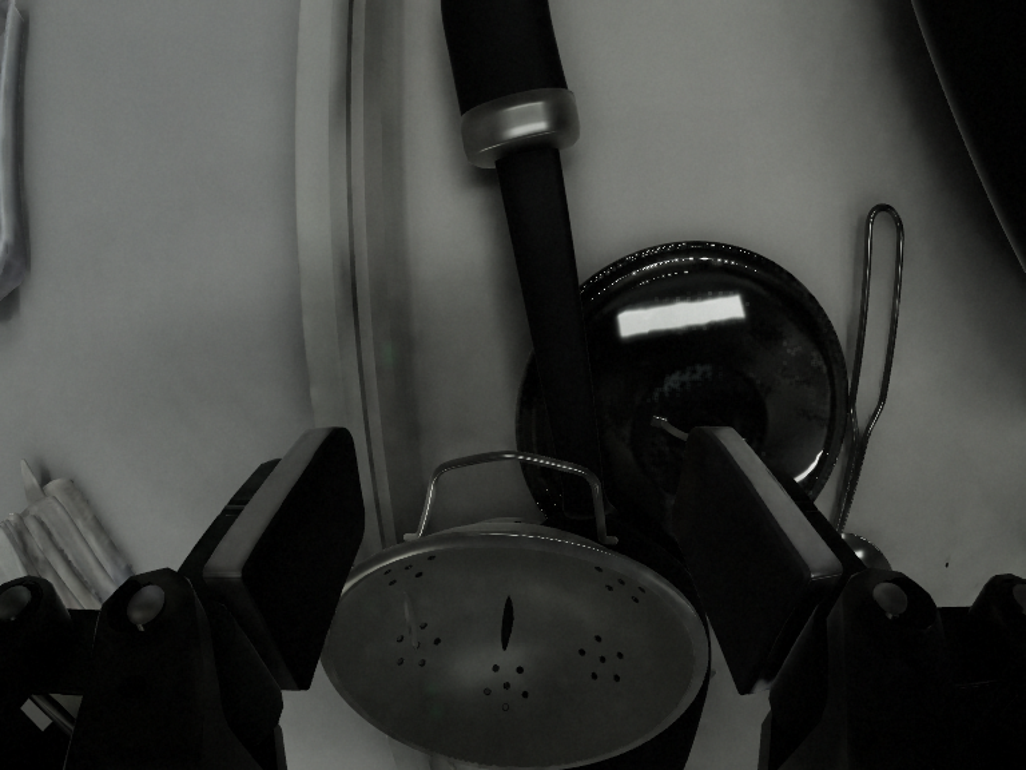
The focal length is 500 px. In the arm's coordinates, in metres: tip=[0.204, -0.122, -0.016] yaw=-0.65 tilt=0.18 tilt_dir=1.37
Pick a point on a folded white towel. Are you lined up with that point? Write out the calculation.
Folded white towel: at (80, 524)
Where the gripper would land: (531, 396)
Gap right in the picture ~ -0.198 m
Gap up in the picture ~ -0.065 m
Picture right, in the arm's axes = (cos(yaw), sin(yaw)) = (cos(-0.65), sin(-0.65)) = (0.796, -0.605)
Picture up, in the arm's axes = (-sin(yaw), cos(yaw)) = (0.605, 0.796)
Move = gap right * picture right + gap up * picture up = -0.198 * (0.796, -0.605) + (-0.065) * (0.605, 0.796) = (-0.197, 0.068) m
Target = tip + move = (0.204, -0.122) + (-0.197, 0.068) = (0.007, -0.054) m
Length of the move = sqrt((-0.197)**2 + 0.068**2) = 0.208 m
Lined up (within 0.02 m)? 0.208 >= 0.02, so no
